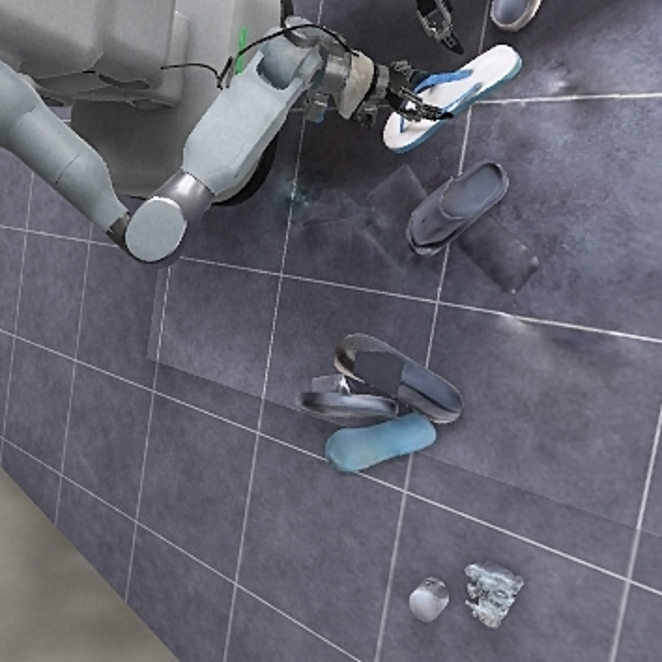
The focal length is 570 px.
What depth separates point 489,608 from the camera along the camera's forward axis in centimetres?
110.4

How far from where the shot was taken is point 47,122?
2.587ft

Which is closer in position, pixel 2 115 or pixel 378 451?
pixel 2 115

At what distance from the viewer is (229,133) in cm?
83.6

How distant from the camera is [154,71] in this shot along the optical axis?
99.7cm

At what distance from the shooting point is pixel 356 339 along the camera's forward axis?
1.20 m

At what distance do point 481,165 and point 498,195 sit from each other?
0.234 feet

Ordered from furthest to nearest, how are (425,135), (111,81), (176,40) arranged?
(176,40), (111,81), (425,135)

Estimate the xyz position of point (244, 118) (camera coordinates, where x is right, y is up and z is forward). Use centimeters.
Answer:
(-13.2, 32.4, 83.8)

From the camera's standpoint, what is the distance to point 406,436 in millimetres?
1236

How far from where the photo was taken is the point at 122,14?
0.90 meters

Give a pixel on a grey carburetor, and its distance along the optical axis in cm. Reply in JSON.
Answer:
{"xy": [500, 582], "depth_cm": 111.5}

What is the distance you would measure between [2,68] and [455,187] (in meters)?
0.83

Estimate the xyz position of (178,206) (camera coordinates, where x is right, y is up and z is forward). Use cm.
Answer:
(-22.4, 18.4, 80.9)

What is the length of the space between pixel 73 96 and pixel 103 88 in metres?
0.12

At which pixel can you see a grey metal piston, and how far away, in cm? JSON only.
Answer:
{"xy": [432, 603], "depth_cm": 115.9}

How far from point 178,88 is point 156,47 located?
0.772ft

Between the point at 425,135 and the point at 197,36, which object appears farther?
the point at 197,36

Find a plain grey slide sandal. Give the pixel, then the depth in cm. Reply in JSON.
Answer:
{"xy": [464, 202], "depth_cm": 115.3}

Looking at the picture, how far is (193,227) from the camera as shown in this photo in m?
0.84
